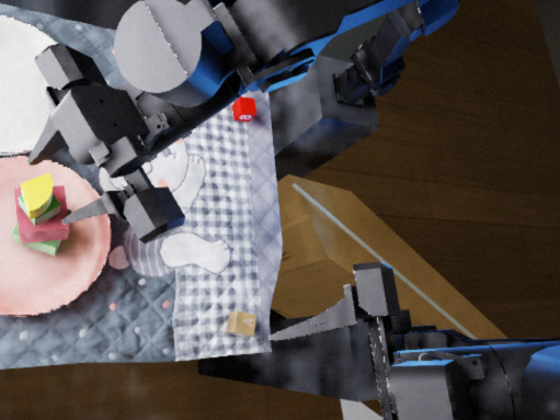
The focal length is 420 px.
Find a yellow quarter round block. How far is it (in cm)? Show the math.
Pixel: (36, 201)
Edge pixels: (34, 178), (44, 210)
Size in the image = √((44 - 34)² + (210 - 178)²) = 34 px
True size ≈ 3.3 cm
Distance = focal length × true size / size in the image = 420 × 3.3 / 34 = 40.8 cm
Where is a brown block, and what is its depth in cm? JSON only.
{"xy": [248, 321], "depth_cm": 59.2}
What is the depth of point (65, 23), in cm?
62.9
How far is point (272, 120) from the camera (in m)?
0.971
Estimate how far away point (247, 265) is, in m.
0.649
